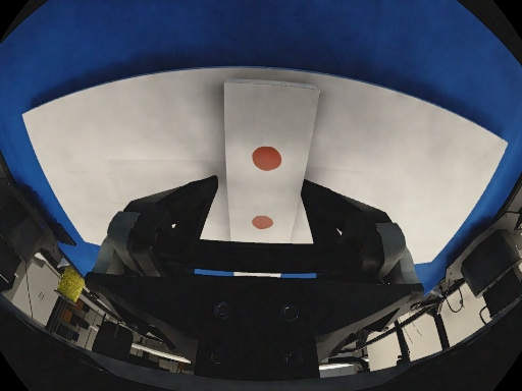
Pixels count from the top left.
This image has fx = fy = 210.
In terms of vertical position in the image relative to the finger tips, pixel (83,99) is further up.
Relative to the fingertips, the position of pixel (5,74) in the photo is higher.
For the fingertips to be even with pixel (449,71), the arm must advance 2 cm.
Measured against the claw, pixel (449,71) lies right.
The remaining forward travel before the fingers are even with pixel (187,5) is 2 cm.
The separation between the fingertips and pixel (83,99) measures 17 cm.
